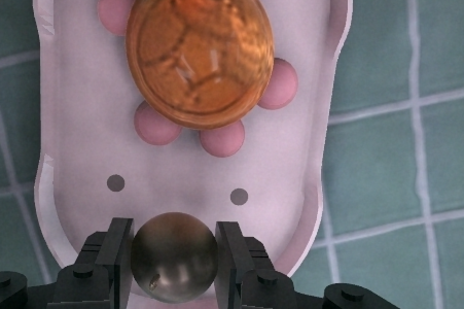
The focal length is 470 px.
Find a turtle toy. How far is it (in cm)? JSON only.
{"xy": [208, 32], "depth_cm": 13.4}
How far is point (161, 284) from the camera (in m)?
0.138
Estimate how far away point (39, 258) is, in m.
0.193
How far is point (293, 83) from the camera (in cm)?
15.8
